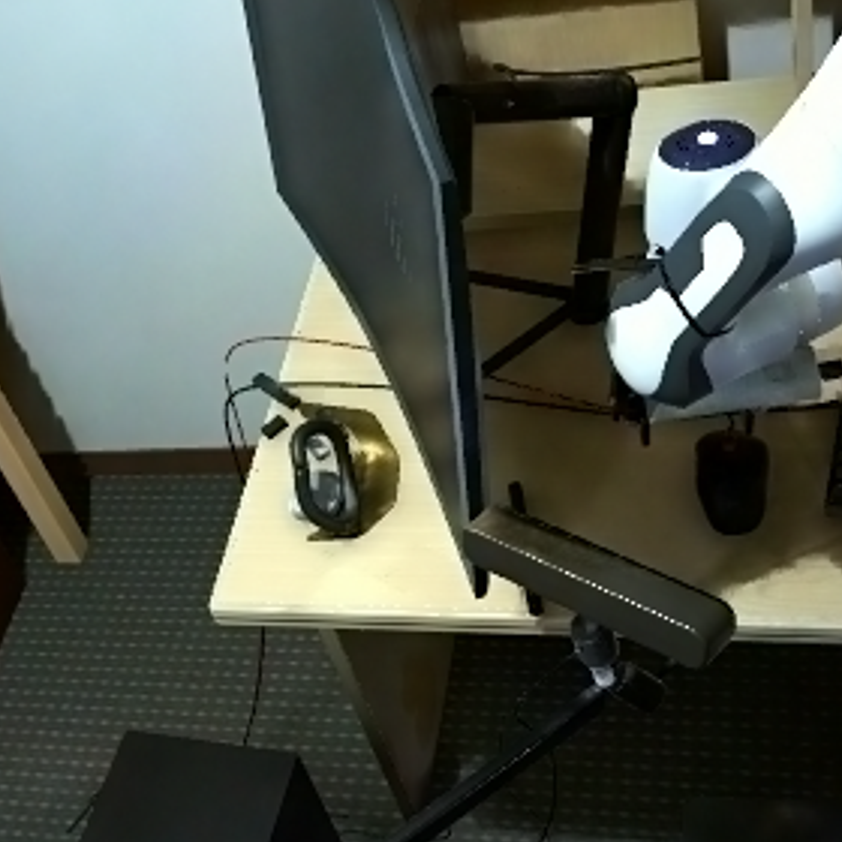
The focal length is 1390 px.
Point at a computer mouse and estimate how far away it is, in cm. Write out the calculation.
Position in the image: (735, 509)
Edge pixels: (695, 481), (769, 481)
Size in pixels = 769 - 695 = 74 px
Actual size ≈ 6.6 cm
Depth = focal length × actual size / size in pixels = 1390 × 6.6 / 74 = 124.0 cm
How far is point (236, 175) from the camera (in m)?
2.079
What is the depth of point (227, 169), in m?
2.074
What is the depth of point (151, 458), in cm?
259.9
